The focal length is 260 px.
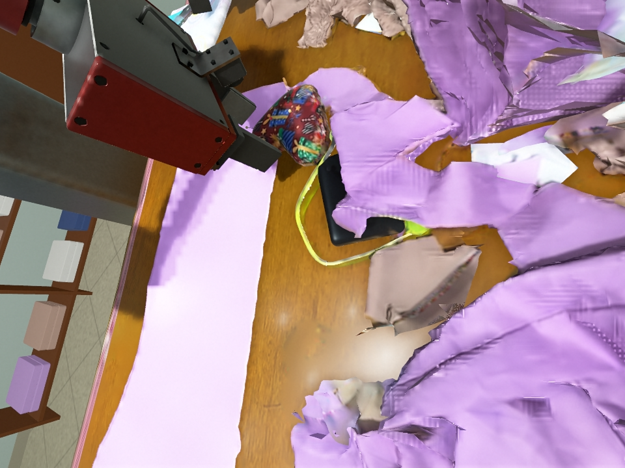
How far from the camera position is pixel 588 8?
0.093 meters

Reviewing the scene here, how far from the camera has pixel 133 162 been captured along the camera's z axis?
54.0cm

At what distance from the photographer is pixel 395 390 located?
172 millimetres

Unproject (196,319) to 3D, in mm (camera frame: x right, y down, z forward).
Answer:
(-131, 96, 296)

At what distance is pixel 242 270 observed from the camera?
11.14 inches

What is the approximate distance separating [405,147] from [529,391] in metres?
0.167

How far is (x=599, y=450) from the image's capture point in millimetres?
122

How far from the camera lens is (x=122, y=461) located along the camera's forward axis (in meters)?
0.299

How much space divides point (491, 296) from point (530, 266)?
32 millimetres

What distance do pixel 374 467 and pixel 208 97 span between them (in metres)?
0.280

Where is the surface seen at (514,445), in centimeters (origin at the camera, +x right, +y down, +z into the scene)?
(9.9, 10.4, 13.1)

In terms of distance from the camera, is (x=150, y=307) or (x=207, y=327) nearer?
(x=207, y=327)

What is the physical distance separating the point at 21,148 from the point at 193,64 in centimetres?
39.5

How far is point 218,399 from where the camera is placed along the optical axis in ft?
0.855

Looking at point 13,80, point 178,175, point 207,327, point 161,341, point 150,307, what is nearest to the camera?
point 207,327

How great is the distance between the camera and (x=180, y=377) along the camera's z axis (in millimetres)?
289

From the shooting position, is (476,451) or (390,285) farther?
(390,285)

